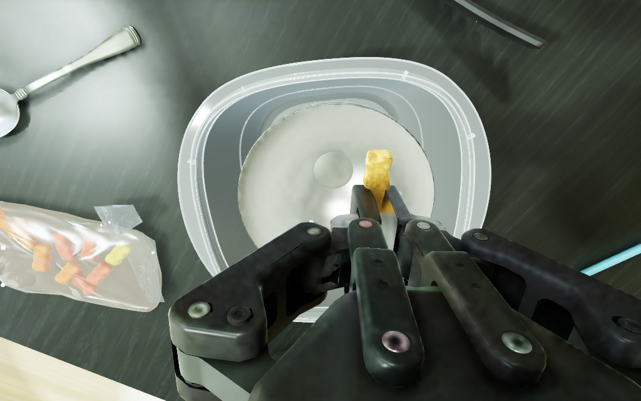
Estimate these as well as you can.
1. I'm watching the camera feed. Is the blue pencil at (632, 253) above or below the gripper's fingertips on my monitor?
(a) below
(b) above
(a) below
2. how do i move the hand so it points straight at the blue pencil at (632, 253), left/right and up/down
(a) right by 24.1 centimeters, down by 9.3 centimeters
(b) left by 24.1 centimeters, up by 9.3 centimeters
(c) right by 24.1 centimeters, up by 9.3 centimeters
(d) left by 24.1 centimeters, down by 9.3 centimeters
(a) right by 24.1 centimeters, down by 9.3 centimeters
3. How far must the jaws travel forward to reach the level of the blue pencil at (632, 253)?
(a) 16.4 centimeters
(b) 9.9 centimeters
(b) 9.9 centimeters
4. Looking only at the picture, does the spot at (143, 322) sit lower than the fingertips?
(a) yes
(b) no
(a) yes
